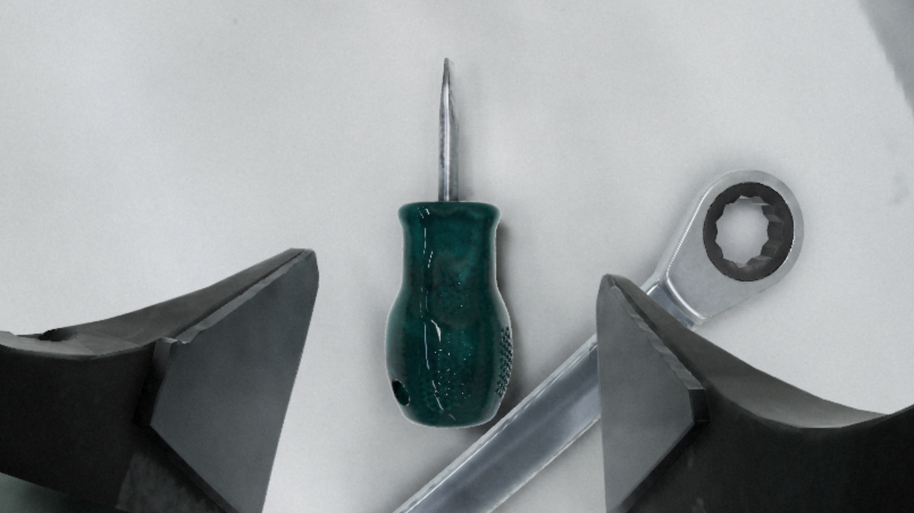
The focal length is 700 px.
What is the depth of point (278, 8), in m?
0.207
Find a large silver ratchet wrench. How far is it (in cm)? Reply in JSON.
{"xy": [496, 454], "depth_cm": 18.9}
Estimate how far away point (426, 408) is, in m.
0.168
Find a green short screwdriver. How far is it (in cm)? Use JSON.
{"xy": [455, 371], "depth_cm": 16.7}
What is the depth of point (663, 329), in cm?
10.7
